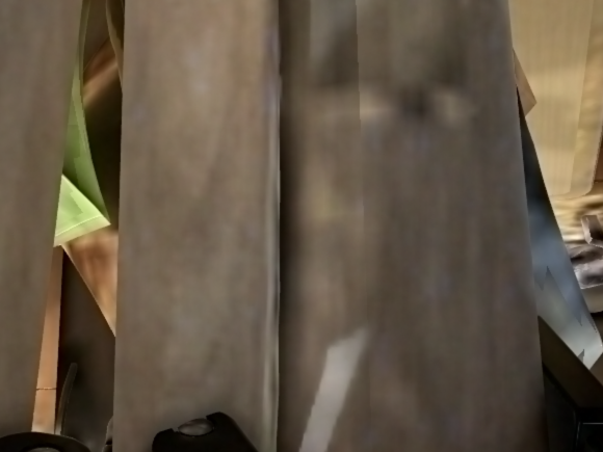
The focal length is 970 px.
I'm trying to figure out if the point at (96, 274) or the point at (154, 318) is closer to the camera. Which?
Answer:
Going with the point at (154, 318).
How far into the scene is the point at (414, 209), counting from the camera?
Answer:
It's roughly 5.3 inches from the lens.
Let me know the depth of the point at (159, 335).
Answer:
Close to 4.8 inches.
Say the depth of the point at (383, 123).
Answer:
Looks like 5.5 inches.
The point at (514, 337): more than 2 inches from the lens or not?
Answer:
yep
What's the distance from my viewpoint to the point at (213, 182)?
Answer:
About 5.2 inches.
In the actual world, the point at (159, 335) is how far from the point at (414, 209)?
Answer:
Estimated: 1.6 inches.
